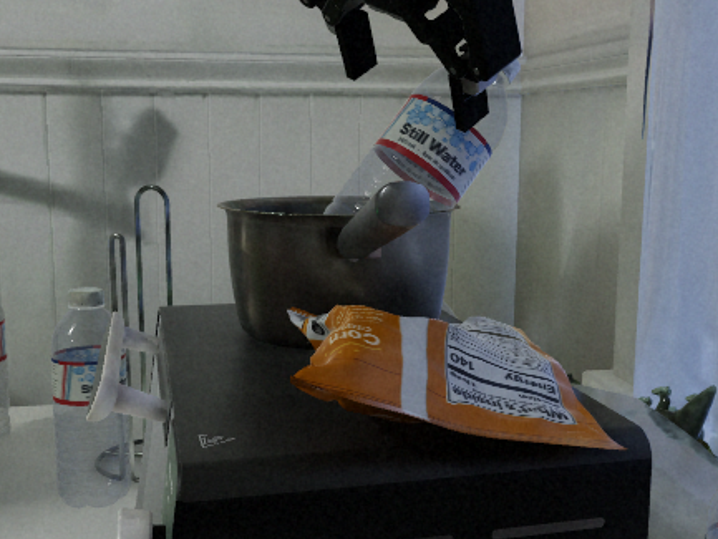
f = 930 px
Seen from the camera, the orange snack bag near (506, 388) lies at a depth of 39.7 cm.
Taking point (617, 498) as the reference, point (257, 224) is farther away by 14.4 cm.
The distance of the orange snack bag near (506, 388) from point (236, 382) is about 15.0 cm.
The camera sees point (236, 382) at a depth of 47.8 cm.
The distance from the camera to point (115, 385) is 46.0 cm.
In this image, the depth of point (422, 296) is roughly 55.4 cm.
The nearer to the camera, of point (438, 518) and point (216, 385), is point (438, 518).
